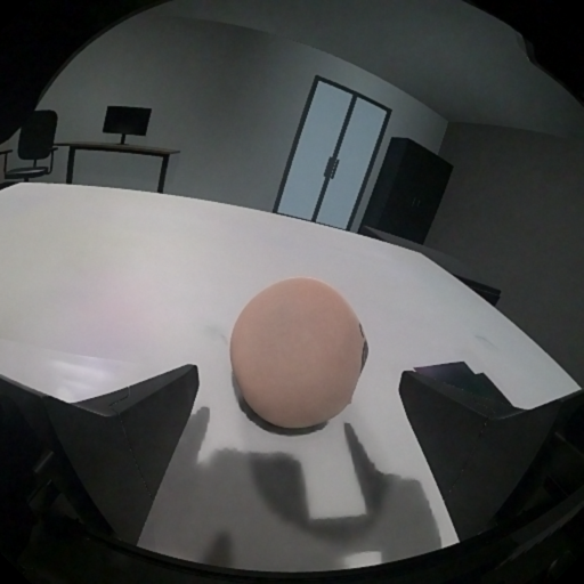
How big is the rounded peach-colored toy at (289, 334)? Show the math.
True span: about 7.9 cm
Edges: (265, 287), (331, 418)
Apparent span = sqrt((331 - 265)^2 + (418 - 287)^2) = 147 px
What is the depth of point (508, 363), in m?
0.318
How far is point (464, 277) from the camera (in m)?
1.145
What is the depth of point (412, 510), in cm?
11.1
